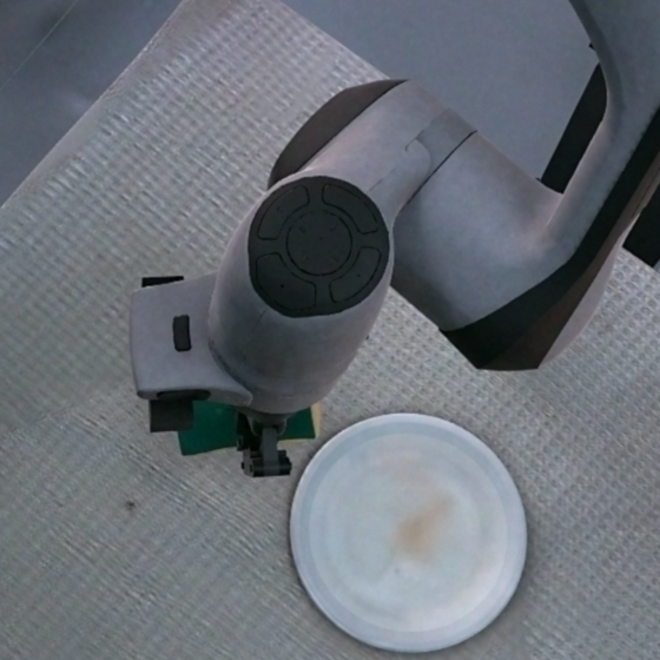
Is the white plate at (424,526) in excess of 96 inches from the lens? Write 1 for yes and 0 for no.

0

Ranking the spot at (443,105) and the spot at (57,456) by distance from the camera, which comes out farther?

the spot at (57,456)

How much distance lies between the white plate at (424,526) and the spot at (217,103), point to point?

~15.0 inches

From this vantage point, how far off is the spot at (232,582)?

~41.0 inches

Could you estimate how far the spot at (532,502) is from the camera?

~42.3 inches

